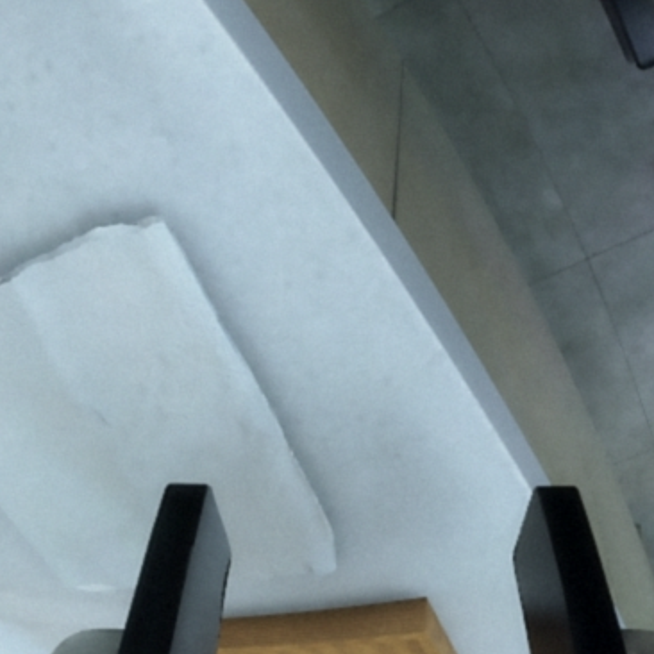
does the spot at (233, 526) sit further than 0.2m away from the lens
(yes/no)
yes

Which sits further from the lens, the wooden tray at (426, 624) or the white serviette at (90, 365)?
the wooden tray

